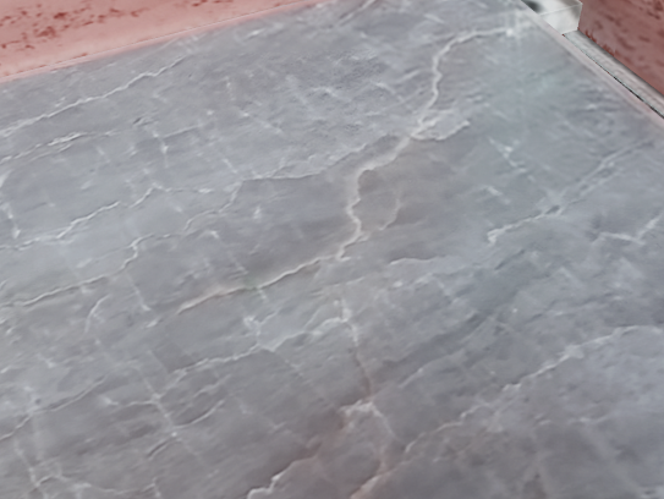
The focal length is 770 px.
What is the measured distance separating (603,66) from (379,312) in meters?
0.263

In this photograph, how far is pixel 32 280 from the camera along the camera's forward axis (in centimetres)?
29.9

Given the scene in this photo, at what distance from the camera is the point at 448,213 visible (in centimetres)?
32.2

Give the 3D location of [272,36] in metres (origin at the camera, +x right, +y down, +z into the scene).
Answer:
(-0.032, -0.117, 0.414)

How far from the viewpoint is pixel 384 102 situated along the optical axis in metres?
0.372

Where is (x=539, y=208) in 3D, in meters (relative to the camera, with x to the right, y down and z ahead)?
(0.081, -0.017, 0.323)

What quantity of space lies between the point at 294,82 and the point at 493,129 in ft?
0.324

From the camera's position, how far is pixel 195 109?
372mm

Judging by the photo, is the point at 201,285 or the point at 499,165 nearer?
the point at 201,285

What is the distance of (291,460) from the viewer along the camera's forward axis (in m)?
0.250

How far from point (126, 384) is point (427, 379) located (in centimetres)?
10.2

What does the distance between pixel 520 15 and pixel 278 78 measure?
0.136 meters

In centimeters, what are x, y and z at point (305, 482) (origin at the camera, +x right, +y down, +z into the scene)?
(-0.9, 7.1, 24.6)

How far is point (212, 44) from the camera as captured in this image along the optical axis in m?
0.411

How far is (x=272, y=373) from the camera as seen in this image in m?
0.271

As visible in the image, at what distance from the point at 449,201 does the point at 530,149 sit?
0.048m

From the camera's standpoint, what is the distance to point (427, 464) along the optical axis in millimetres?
251

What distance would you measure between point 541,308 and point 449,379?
4.6 centimetres

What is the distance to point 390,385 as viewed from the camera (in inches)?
10.58
